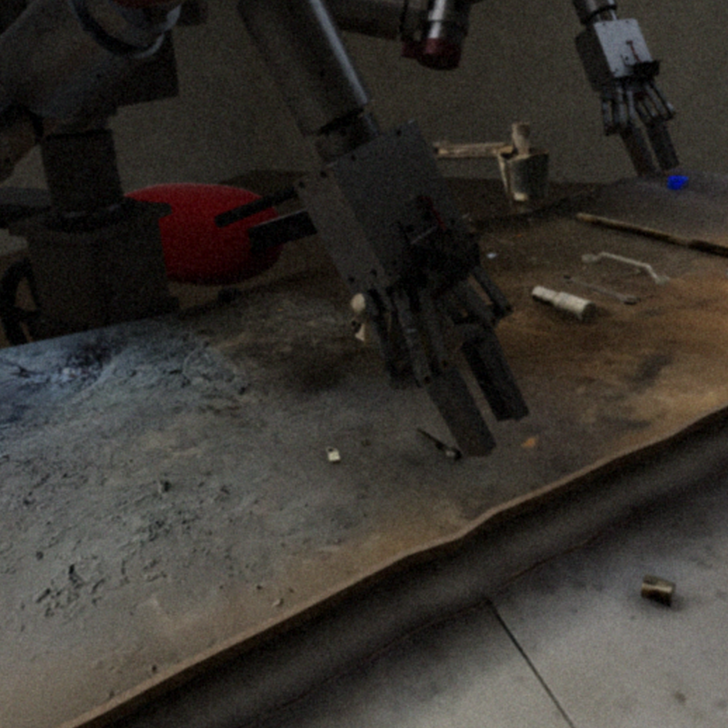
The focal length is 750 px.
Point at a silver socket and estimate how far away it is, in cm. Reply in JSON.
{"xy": [576, 311], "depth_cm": 79.3}
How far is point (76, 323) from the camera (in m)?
1.062
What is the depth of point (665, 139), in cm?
101.0
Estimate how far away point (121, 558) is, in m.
0.498
